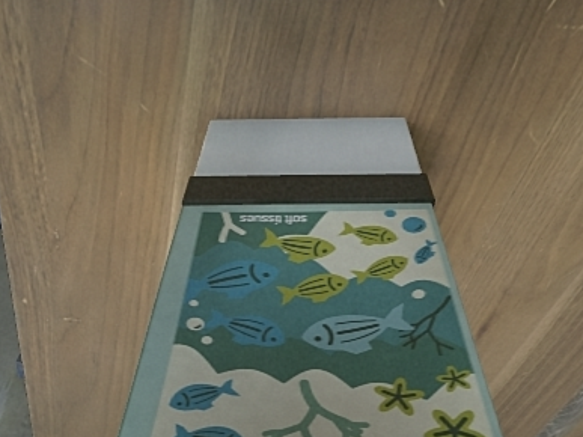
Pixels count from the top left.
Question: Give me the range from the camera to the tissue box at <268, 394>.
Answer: 16.9 centimeters

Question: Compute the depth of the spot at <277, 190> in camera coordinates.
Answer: 24.7 centimeters

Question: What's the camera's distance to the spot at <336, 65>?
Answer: 29.0 centimeters

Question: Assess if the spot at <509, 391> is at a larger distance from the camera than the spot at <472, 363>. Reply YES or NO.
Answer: YES

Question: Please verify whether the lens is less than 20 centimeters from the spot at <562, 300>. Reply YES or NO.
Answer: NO

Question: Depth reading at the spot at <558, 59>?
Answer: 28.6 centimeters

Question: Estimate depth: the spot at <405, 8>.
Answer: 27.2 centimeters

